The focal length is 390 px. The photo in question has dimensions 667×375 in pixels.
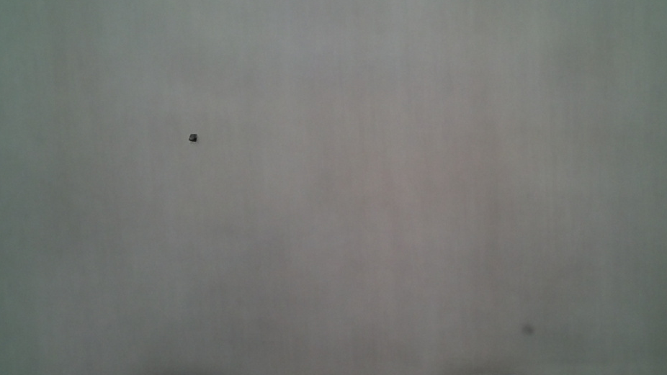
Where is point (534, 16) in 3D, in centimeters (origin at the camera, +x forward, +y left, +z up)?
(9.6, -4.9, 4.2)

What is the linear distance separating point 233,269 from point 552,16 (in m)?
0.101

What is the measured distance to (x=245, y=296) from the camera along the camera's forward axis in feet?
0.326

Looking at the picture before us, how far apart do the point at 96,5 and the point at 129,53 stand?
14 mm

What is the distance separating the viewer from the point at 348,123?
0.097 meters

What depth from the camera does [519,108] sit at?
0.097 metres

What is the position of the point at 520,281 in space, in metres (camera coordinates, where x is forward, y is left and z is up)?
(0.099, -0.048, -0.024)

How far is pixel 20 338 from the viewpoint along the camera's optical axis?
0.100 m

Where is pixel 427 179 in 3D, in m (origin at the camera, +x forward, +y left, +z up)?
(0.098, -0.024, 0.002)

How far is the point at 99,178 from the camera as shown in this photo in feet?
0.321

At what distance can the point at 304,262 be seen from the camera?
3.89 inches

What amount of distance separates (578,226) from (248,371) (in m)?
0.091

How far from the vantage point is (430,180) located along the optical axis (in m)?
0.098

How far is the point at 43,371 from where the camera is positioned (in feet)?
0.328

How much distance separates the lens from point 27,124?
9.7cm

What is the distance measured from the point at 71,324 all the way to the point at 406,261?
3.38 inches

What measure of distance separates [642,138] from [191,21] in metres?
0.115

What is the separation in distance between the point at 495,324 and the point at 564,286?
0.78 inches
